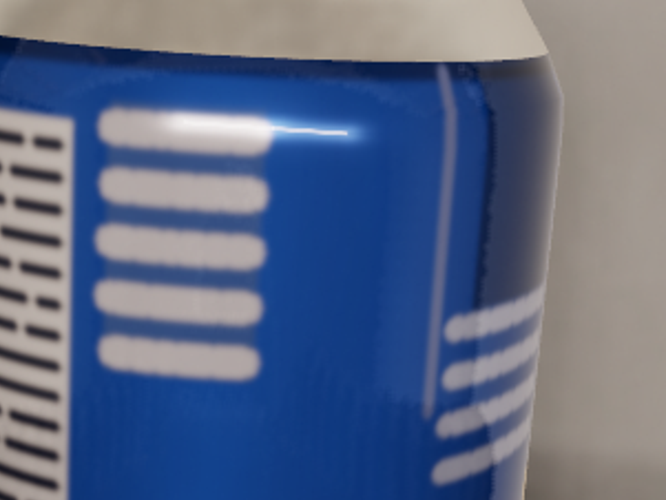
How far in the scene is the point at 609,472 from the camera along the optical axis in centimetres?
19.5

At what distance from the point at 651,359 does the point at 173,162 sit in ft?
0.314

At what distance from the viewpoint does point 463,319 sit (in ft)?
0.423

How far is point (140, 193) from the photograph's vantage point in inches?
4.65

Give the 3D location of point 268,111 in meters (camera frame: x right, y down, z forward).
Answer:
(-0.005, -0.011, 0.117)

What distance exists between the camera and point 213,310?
0.120 metres

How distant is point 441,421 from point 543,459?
69 mm

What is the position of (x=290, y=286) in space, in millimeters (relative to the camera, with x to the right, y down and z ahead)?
(-4, 3, 120)

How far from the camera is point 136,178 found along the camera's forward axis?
0.118 metres

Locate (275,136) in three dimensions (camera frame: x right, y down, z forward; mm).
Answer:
(-5, -9, 117)

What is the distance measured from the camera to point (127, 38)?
11.9cm

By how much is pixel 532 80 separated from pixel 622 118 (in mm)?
55

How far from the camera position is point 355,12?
0.121m

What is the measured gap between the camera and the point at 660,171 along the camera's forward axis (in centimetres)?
18.6

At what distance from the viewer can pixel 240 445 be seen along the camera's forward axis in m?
0.122
